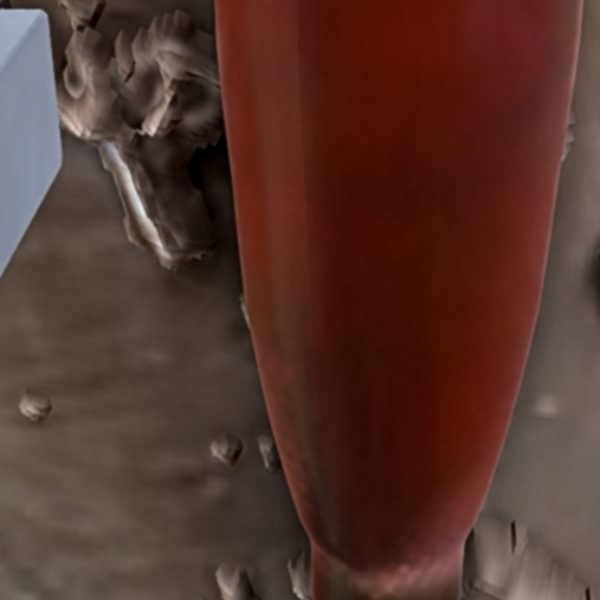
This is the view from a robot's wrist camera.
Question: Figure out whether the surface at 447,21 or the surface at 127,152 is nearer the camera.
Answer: The surface at 447,21

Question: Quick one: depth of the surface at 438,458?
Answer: 12.2 cm

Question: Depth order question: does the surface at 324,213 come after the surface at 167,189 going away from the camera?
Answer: No

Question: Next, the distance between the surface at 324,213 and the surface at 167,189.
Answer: 2.8 cm

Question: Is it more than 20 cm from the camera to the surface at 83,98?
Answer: No

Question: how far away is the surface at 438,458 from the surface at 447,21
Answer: 3.8 cm

